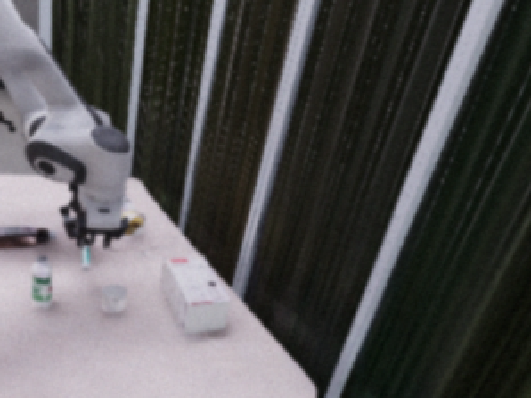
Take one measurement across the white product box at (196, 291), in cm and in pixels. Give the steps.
True size ≈ 13.2 cm
Edges: (169, 304), (218, 281)
Size in the image = √((218 - 169)² + (304 - 281)²) = 54 px
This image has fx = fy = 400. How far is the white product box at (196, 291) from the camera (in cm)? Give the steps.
Distance = focal length · true size / size in the image = 400 · 13.2 / 54 = 97.8 cm
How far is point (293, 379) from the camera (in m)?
0.876
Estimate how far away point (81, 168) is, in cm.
75.4
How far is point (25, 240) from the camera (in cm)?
102.9
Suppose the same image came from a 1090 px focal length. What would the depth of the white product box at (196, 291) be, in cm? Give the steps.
Distance = focal length · true size / size in the image = 1090 · 13.2 / 54 = 266.4 cm
